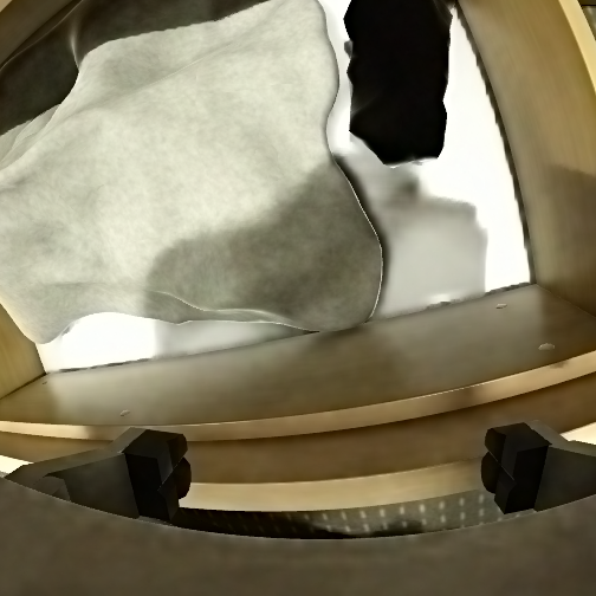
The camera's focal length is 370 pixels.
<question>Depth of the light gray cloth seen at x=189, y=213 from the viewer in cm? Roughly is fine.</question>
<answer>26 cm</answer>
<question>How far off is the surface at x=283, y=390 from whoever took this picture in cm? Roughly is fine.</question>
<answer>21 cm</answer>
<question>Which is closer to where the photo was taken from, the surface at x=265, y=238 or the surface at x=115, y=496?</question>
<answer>the surface at x=115, y=496</answer>
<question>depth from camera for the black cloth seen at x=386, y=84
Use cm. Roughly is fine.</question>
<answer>21 cm</answer>
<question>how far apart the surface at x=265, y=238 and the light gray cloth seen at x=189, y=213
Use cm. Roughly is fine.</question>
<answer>6 cm</answer>
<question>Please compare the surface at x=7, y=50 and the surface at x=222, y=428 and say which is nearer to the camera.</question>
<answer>the surface at x=222, y=428</answer>
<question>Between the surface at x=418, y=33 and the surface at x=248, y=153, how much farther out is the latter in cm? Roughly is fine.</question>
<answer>6 cm</answer>
